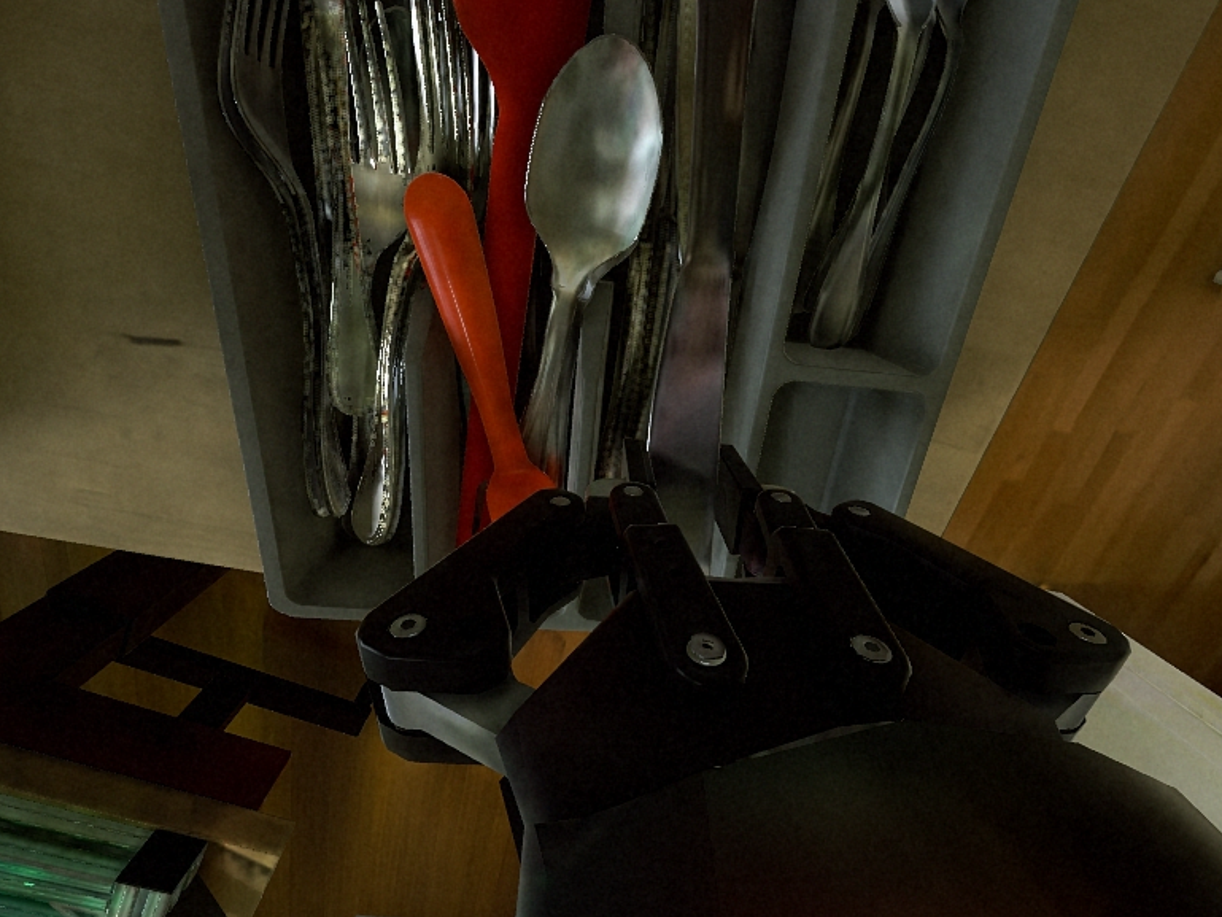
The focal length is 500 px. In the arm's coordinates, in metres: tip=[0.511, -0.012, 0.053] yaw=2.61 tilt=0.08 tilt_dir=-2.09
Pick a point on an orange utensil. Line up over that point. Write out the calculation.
Orange utensil: at (436, 202)
Where the gripper would land: (658, 429)
Gap right in the image: about -0.082 m
Gap up in the image: about 0.078 m
Image right, in the arm's axes = (cos(yaw), sin(yaw)) = (cos(2.61), sin(2.61)) = (-0.862, 0.507)
Image up, in the arm's axes = (-sin(yaw), cos(yaw)) = (-0.507, -0.862)
Move = gap right * image right + gap up * image up = -0.082 * (-0.862, 0.507) + 0.078 * (-0.507, -0.862) = (0.031, -0.109) m
Target = tip + move = (0.511, -0.012) + (0.031, -0.109) = (0.542, -0.121) m
Length of the move = sqrt(0.031^2 + (-0.109)^2) = 0.113 m
Lined up to begin with (within 0.02 m)? 0.113 >= 0.02, so no
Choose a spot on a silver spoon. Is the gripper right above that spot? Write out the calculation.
Silver spoon: at (588, 167)
Where the gripper would land: (658, 429)
Gap right in the image: about -0.034 m
Gap up in the image: about 0.094 m
Image right, in the arm's axes = (cos(yaw), sin(yaw)) = (cos(2.61), sin(2.61)) = (-0.862, 0.507)
Image up, in the arm's axes = (-sin(yaw), cos(yaw)) = (-0.507, -0.862)
Move = gap right * image right + gap up * image up = -0.034 * (-0.862, 0.507) + 0.094 * (-0.507, -0.862) = (-0.018, -0.098) m
Target = tip + move = (0.511, -0.012) + (-0.018, -0.098) = (0.493, -0.110) m
Length of the move = sqrt((-0.018)^2 + (-0.098)^2) = 0.100 m
Lined up (within 0.02 m)? 0.100 >= 0.02, so no
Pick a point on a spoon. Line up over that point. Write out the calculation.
Spoon: at (846, 283)
Where the gripper would land: (658, 429)
Gap right in the image: about 0.068 m
Gap up in the image: about 0.063 m
Image right, in the arm's axes = (cos(yaw), sin(yaw)) = (cos(2.61), sin(2.61)) = (-0.862, 0.507)
Image up, in the arm's axes = (-sin(yaw), cos(yaw)) = (-0.507, -0.862)
Move = gap right * image right + gap up * image up = 0.068 * (-0.862, 0.507) + 0.063 * (-0.507, -0.862) = (-0.091, -0.020) m
Target = tip + move = (0.511, -0.012) + (-0.091, -0.020) = (0.420, -0.032) m
Length of the move = sqrt((-0.091)^2 + (-0.020)^2) = 0.093 m
Lined up to begin with (within 0.02 m)? 0.093 >= 0.02, so no
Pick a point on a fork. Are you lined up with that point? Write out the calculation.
Fork: at (431, 161)
Where the gripper would land: (658, 429)
Gap right in the image: about -0.089 m
Gap up in the image: about 0.094 m
Image right, in the arm's axes = (cos(yaw), sin(yaw)) = (cos(2.61), sin(2.61)) = (-0.862, 0.507)
Image up, in the arm's axes = (-sin(yaw), cos(yaw)) = (-0.507, -0.862)
Move = gap right * image right + gap up * image up = -0.089 * (-0.862, 0.507) + 0.094 * (-0.507, -0.862) = (0.029, -0.126) m
Target = tip + move = (0.511, -0.012) + (0.029, -0.126) = (0.540, -0.138) m
Length of the move = sqrt(0.029^2 + (-0.126)^2) = 0.129 m
Lined up (within 0.02 m)? 0.129 >= 0.02, so no
